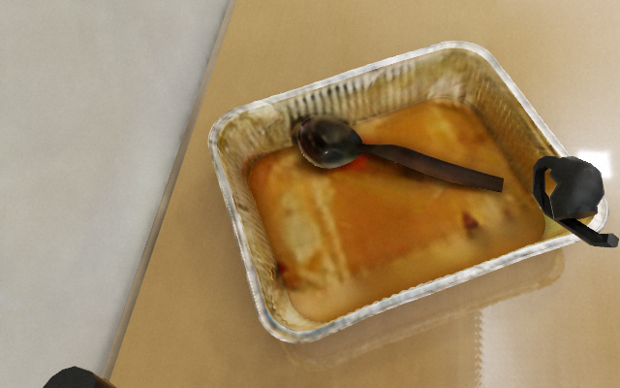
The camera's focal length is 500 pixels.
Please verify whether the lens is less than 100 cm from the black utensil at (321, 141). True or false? True
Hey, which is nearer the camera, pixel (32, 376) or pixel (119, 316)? Pixel (32, 376)
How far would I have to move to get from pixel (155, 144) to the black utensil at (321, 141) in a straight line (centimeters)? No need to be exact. 20 cm
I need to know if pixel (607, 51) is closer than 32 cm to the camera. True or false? False
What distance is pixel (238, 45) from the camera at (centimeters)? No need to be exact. 69 cm
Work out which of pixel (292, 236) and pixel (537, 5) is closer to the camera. Pixel (292, 236)
